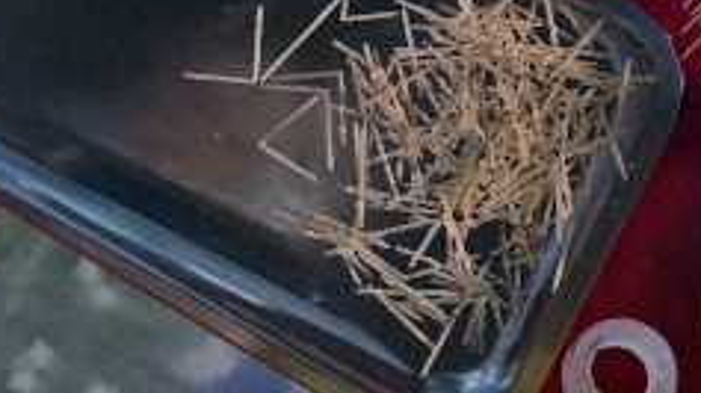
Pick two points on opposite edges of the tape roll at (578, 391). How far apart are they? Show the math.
Physical size ~ 4.7 cm
Edges: (561, 375), (677, 375)
Size in the image = 677 - 561 = 116 px
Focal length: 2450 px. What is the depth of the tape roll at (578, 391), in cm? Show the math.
Distance from the camera = focal length * physical size / size in the image = 2450 * 4.7 / 116 = 99.3 cm
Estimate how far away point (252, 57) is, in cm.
104.8
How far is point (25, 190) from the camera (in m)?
1.022
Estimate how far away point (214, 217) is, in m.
1.027
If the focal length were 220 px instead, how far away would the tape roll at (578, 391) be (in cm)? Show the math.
Distance from the camera = focal length * physical size / size in the image = 220 * 4.7 / 116 = 8.9 cm
